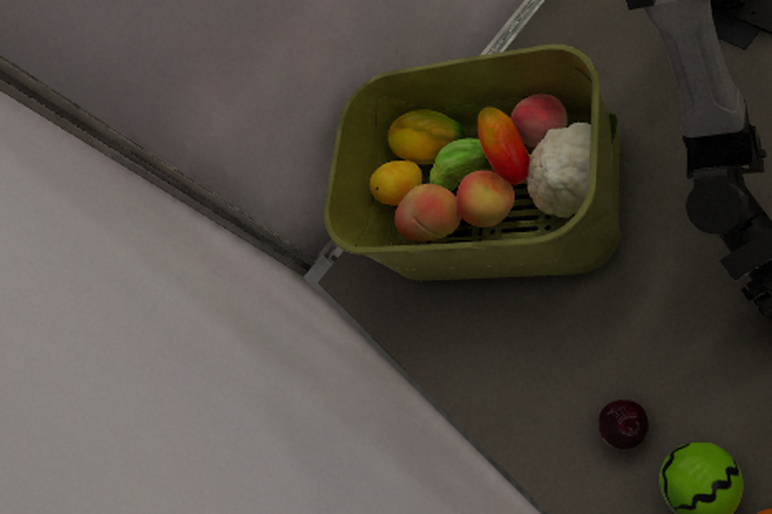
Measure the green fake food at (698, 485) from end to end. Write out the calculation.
True size ≈ 8.5 cm
Edges: (674, 510), (730, 454)
Apparent size = √((730 - 674)² + (510 - 454)²) = 79 px
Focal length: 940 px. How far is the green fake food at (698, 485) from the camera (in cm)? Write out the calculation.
Depth = focal length · true size / apparent size = 940 · 8.5 / 79 = 101.1 cm
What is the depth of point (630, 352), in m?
1.162
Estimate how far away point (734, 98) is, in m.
1.032
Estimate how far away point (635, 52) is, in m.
1.360
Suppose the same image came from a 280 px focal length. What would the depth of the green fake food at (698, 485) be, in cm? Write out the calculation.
Depth = focal length · true size / apparent size = 280 · 8.5 / 79 = 30.1 cm
